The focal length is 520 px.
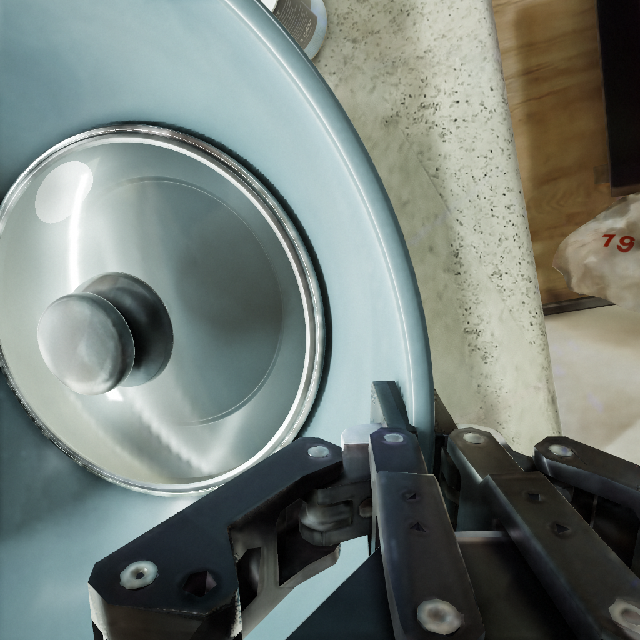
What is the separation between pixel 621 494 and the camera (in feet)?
0.35

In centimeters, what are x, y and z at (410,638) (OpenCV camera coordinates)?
(1.1, 4.0, 6.5)

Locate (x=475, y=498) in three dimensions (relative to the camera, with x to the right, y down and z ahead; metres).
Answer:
(0.032, 0.037, 0.107)

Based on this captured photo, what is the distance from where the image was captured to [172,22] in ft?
0.57

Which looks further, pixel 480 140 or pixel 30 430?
pixel 480 140

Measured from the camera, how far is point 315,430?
0.807 feet

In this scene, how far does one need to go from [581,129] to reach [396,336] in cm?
132.5

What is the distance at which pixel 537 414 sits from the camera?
57.0 cm

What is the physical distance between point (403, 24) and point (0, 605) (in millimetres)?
558

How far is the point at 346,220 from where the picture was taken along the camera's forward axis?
7.43 inches

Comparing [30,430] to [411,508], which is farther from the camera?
[30,430]

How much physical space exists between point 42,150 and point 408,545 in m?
0.26

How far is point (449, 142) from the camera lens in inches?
20.87

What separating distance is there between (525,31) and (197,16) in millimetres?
1331

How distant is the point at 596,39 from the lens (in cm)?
119.3

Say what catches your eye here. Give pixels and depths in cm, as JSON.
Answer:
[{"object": "glass pot lid", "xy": [100, 266], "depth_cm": 24.0}]

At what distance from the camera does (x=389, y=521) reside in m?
0.09

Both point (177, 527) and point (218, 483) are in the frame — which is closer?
point (177, 527)
